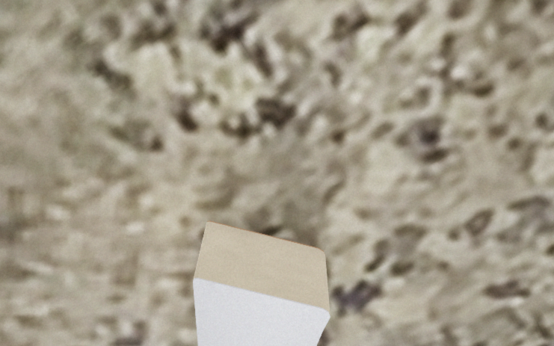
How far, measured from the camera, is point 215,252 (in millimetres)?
111

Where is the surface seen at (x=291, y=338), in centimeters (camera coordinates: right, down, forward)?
(0.2, 2.6, 10.8)

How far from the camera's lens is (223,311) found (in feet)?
0.348

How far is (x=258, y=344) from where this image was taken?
109mm

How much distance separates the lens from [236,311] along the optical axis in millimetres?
106

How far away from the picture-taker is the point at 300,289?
10.9 cm

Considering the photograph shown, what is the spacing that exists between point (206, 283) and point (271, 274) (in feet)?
0.037

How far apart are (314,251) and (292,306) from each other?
1.7 centimetres

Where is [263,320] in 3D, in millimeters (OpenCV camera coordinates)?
(-2, 23, 107)

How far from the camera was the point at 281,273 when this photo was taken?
111 millimetres

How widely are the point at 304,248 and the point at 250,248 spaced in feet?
0.034

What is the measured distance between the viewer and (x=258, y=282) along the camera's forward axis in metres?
0.107

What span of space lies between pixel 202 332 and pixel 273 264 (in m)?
0.016

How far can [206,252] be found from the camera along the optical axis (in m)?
0.111

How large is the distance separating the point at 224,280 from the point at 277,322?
1.1cm

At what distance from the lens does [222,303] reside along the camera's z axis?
10.5 cm

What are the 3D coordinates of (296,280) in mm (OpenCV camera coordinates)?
(3, 17, 110)
